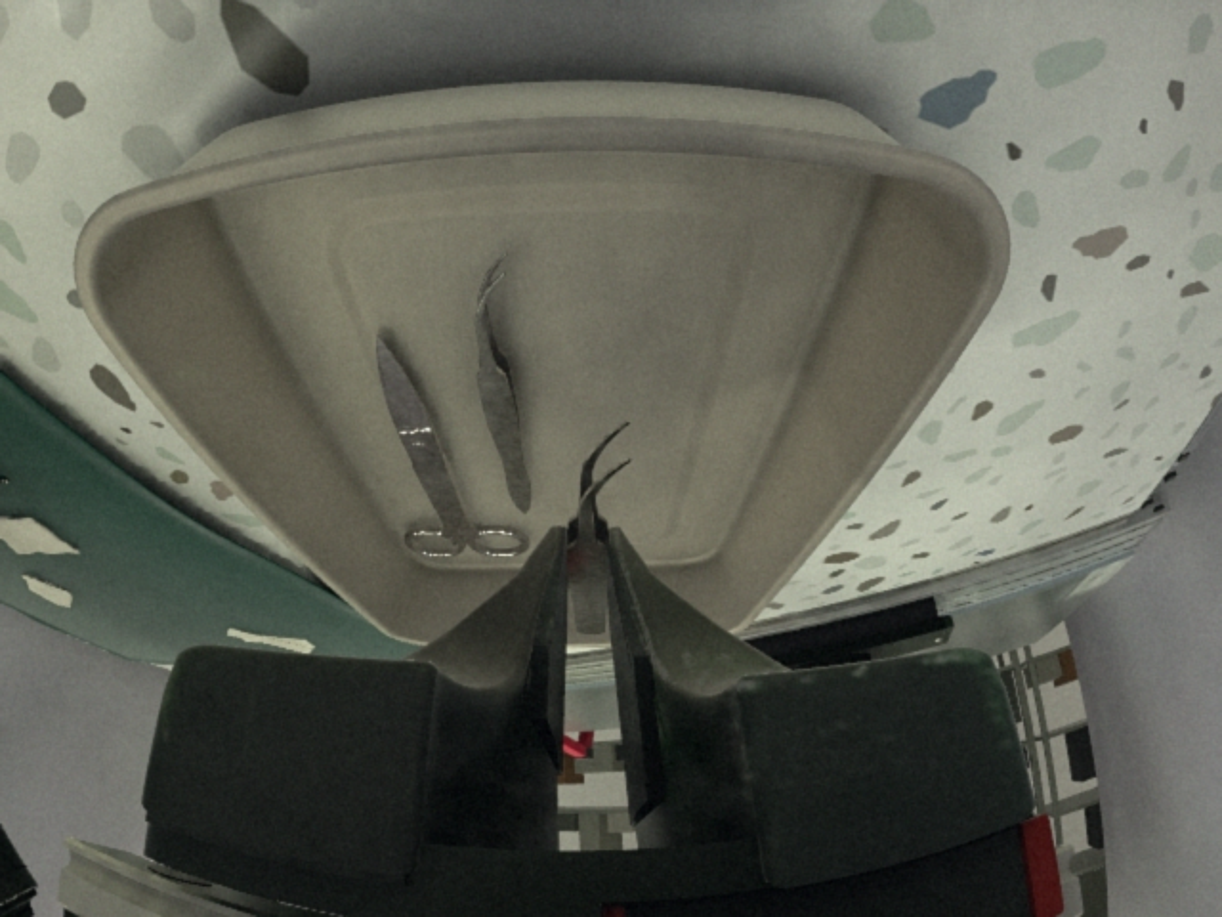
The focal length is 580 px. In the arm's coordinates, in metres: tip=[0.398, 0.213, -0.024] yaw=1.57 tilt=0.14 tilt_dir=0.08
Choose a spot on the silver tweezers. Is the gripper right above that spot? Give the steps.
Silver tweezers: at (503, 402)
Going straight down, the gripper lands at: (584, 394)
Error right in the picture ≈ -0.022 m
Error up in the picture ≈ 0.007 m
Picture right, in the arm's axes = (cos(yaw), sin(yaw)) = (cos(1.57), sin(1.57)) = (0.001, 1.000)
Picture up, in the arm's axes = (-sin(yaw), cos(yaw)) = (-1.000, 0.001)
Move = error right × picture right + error up × picture up = -0.022 × (0.001, 1.000) + 0.007 × (-1.000, 0.001) = (-0.007, -0.022) m
Goal = tip + move = (0.398, 0.213) + (-0.007, -0.022) = (0.391, 0.191) m
Length of the move = √((-0.007)² + (-0.022)²) = 0.023 m
Lined up (within 0.02 m)? 0.023 ≥ 0.02, so no
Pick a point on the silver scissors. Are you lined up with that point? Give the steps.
Silver scissors: at (438, 476)
Going straight down, the gripper lands at: (584, 394)
Error right in the picture ≈ -0.051 m
Error up in the picture ≈ -0.034 m
Picture right, in the arm's axes = (cos(yaw), sin(yaw)) = (cos(1.57), sin(1.57)) = (0.001, 1.000)
Picture up, in the arm's axes = (-sin(yaw), cos(yaw)) = (-1.000, 0.001)
Move = error right × picture right + error up × picture up = -0.051 × (0.001, 1.000) + (-0.034) × (-1.000, 0.001) = (0.034, -0.051) m
Goal = tip + move = (0.398, 0.213) + (0.034, -0.051) = (0.432, 0.162) m
Length of the move = √(0.034² + (-0.051)²) = 0.061 m
Lined up (within 0.02 m)? 0.061 ≥ 0.02, so no
